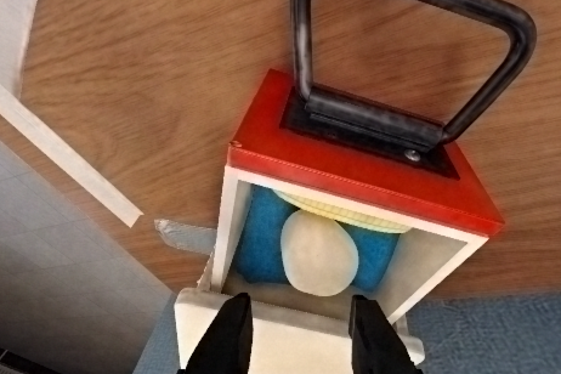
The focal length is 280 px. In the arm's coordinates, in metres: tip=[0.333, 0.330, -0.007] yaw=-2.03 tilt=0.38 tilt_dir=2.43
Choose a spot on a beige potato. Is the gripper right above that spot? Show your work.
Beige potato: at (315, 239)
Spot straight below the gripper: (303, 280)
Error right in the image ≈ 0.005 m
Error up in the image ≈ 0.022 m
Image right, in the arm's axes = (cos(yaw), sin(yaw)) = (cos(-2.03), sin(-2.03)) = (-0.443, -0.896)
Image up, in the arm's axes = (-sin(yaw), cos(yaw)) = (0.896, -0.443)
Move = error right × image right + error up × image up = 0.005 × (-0.443, -0.896) + 0.022 × (0.896, -0.443) = (0.017, -0.014) m
Goal = tip + move = (0.333, 0.330) + (0.017, -0.014) = (0.350, 0.316) m
Length of the move = √(0.017² + (-0.014)²) = 0.022 m
Lined up (within 0.02 m)? 0.022 ≥ 0.02, so no
